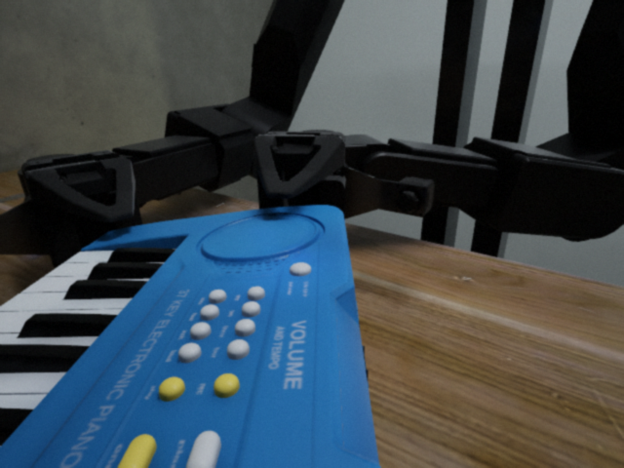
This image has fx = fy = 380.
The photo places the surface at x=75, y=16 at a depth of 84 cm.
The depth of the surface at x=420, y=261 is 39 cm.
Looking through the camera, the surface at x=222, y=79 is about 119 cm away.
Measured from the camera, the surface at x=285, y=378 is 10 cm away.
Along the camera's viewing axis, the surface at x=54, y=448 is 9 cm out.
